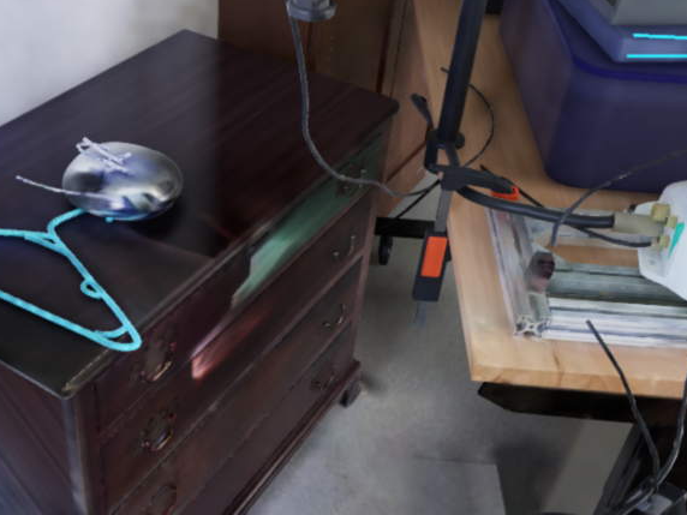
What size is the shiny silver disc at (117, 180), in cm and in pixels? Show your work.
Real size ≈ 16.5 cm
Edges: (66, 170), (180, 193)
Size in the image = √((180 − 66)² + (193 − 170)²) = 116 px
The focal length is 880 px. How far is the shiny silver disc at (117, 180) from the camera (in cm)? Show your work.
Distance = focal length × real size ÷ size in the image = 880 × 16.5 ÷ 116 = 125.2 cm
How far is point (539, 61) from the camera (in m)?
1.427
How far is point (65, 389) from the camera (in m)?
0.998
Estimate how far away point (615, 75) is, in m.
1.207
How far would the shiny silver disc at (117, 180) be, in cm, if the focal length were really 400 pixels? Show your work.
Distance = focal length × real size ÷ size in the image = 400 × 16.5 ÷ 116 = 56.9 cm
